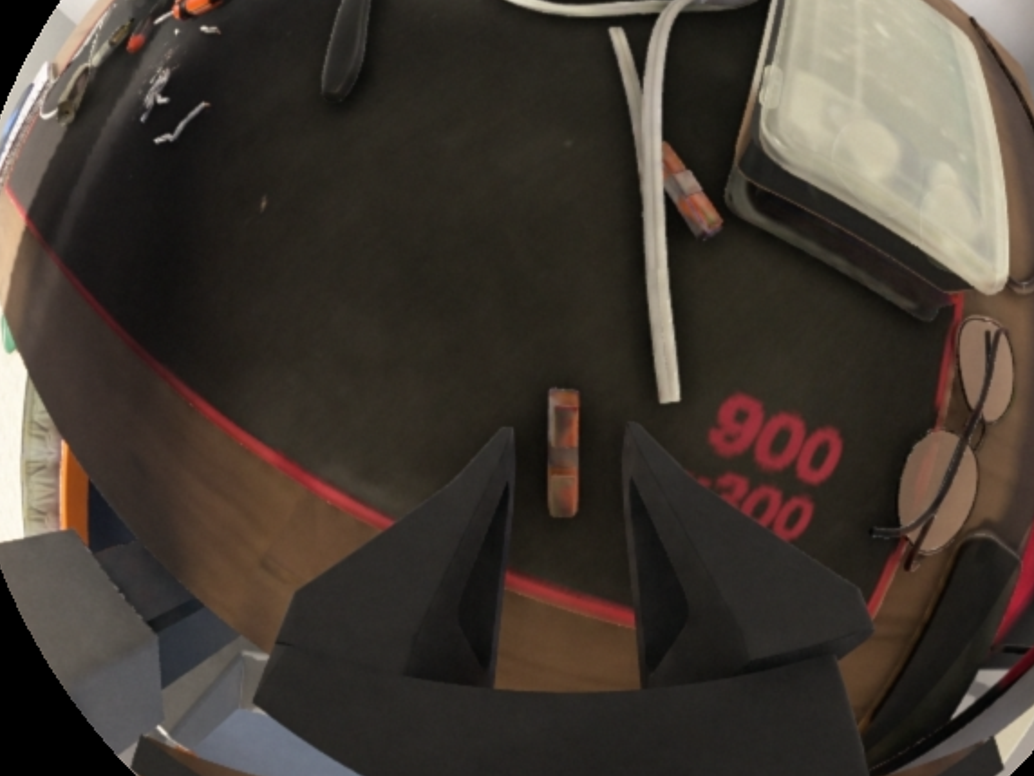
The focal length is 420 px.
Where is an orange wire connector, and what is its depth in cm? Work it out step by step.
Position in the image: (561, 482)
Endpoints: (563, 388), (563, 517)
Apparent span = 517 - 388 = 129 px
Actual span ~ 3.9 cm
Depth = focal length * actual span / apparent span = 420 * 3.9 / 129 = 12.7 cm
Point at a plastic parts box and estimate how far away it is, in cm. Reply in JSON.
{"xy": [892, 109], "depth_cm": 9.6}
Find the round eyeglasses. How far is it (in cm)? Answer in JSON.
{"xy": [935, 507], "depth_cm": 11.6}
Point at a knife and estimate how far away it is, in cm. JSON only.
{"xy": [358, 0], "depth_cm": 13.8}
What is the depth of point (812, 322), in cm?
13.5
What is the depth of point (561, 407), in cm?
12.2
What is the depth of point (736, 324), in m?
0.134
